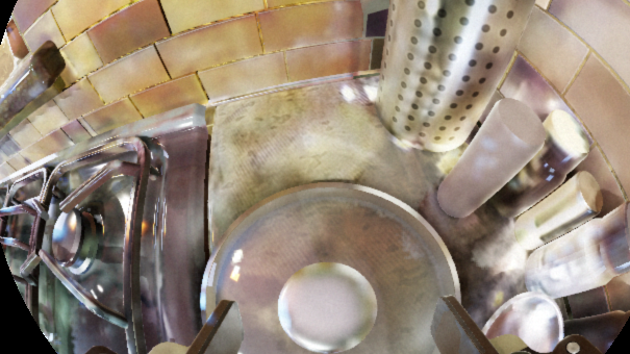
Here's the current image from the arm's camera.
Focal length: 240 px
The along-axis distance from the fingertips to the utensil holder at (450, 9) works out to 3.4 centimeters.
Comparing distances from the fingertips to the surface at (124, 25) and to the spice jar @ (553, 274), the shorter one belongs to the spice jar @ (553, 274).
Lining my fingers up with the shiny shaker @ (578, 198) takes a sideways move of 15.9 centimeters right.
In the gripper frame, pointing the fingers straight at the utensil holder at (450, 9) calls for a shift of 6.7 centimeters right and 14.7 centimeters up.
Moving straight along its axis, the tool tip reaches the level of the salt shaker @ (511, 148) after 1.9 centimeters.
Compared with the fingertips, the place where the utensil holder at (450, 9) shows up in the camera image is higher.
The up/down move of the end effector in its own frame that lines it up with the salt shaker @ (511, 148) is 6.7 centimeters up.
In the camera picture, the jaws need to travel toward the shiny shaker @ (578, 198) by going up.
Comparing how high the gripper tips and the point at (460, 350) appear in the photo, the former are higher.
